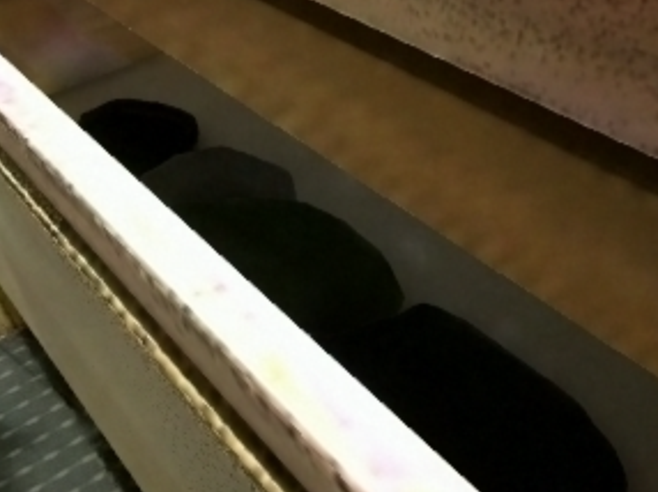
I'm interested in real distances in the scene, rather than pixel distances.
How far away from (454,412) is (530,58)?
0.670 feet

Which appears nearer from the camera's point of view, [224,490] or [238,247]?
[224,490]

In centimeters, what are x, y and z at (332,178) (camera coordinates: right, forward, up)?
(0.2, 52.7, 4.9)

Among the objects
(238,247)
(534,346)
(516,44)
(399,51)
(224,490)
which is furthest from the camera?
(534,346)

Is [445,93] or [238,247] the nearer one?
[445,93]

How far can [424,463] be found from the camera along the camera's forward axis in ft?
0.481

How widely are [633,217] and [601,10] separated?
0.040m

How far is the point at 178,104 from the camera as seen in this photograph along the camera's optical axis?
1.986ft

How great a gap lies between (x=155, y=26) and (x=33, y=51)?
0.374 meters

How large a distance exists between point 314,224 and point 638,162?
0.267m

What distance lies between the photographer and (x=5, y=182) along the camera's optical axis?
0.951ft

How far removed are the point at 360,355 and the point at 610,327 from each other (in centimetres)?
18.3

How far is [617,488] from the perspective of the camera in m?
0.320

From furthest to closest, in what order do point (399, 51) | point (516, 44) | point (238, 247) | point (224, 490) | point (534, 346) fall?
point (534, 346)
point (238, 247)
point (224, 490)
point (399, 51)
point (516, 44)

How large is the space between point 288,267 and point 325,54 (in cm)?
18.8

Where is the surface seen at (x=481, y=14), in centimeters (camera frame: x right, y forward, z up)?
(3.2, 15.6, 4.9)

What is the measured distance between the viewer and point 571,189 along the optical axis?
15.7cm

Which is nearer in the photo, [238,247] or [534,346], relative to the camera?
[238,247]

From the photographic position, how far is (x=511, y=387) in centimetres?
34.2

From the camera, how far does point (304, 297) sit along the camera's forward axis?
0.370 m

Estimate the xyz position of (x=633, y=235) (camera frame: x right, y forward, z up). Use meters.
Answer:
(0.060, 0.150, 0.002)

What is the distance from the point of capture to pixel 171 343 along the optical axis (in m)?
0.217

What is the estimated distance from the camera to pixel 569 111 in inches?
5.90
